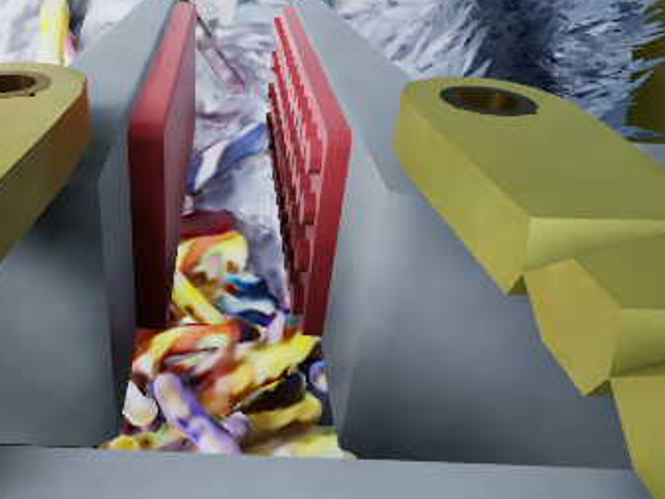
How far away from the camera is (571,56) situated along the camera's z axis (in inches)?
13.35

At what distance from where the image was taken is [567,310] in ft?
0.086

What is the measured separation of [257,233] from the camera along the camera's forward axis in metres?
0.199

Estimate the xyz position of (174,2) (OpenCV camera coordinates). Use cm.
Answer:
(-2.4, -3.7, 9.0)

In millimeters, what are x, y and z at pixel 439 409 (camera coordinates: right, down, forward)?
(7, 12, 50)

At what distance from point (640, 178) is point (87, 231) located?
31 millimetres

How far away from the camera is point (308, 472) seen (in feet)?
0.069

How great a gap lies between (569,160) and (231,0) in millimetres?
190

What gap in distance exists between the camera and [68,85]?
0.123ft

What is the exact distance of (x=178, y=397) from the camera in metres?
0.156

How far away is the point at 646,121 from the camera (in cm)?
50.4

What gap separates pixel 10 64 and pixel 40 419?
27 millimetres

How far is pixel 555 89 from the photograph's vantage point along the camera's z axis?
0.330 meters

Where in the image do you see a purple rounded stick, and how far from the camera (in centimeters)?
(204, 427), 15.7 centimeters
